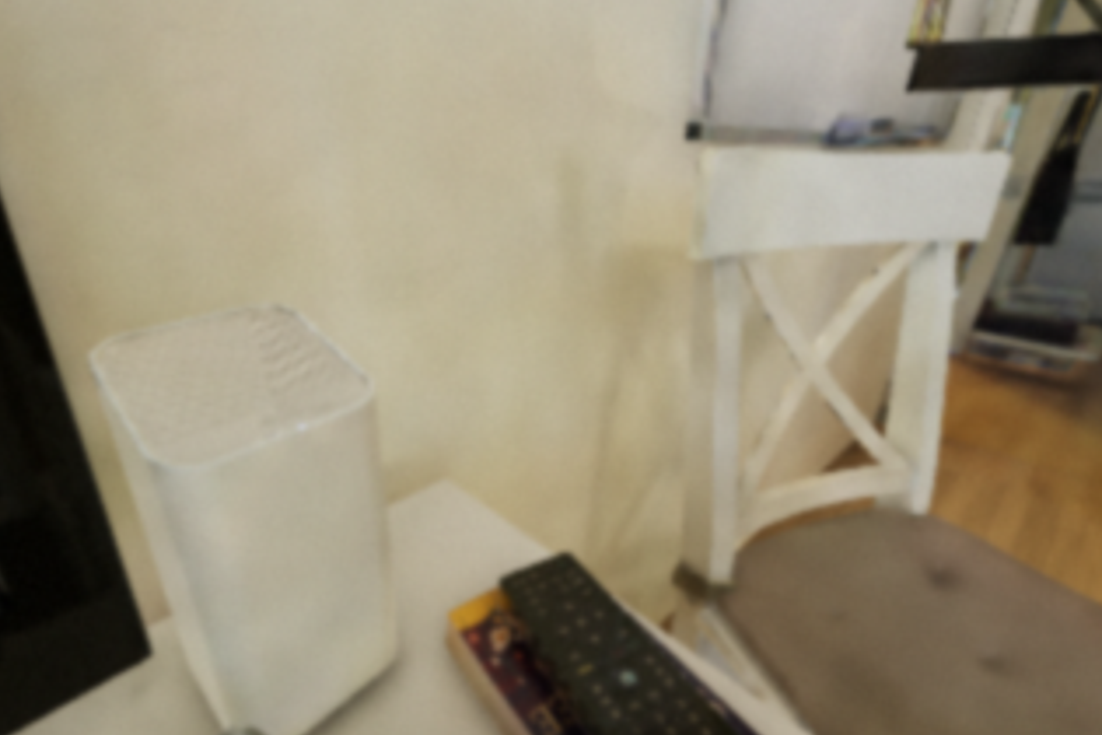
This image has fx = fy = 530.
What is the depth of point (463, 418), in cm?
54.9
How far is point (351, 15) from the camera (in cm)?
36.1
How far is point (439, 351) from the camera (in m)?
0.501
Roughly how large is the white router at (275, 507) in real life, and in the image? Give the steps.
True span ≈ 22.6 cm
Opposite edges: (210, 315), (341, 703)
Span in pixels = √((341 - 210)² + (703 - 315)²) = 410 px
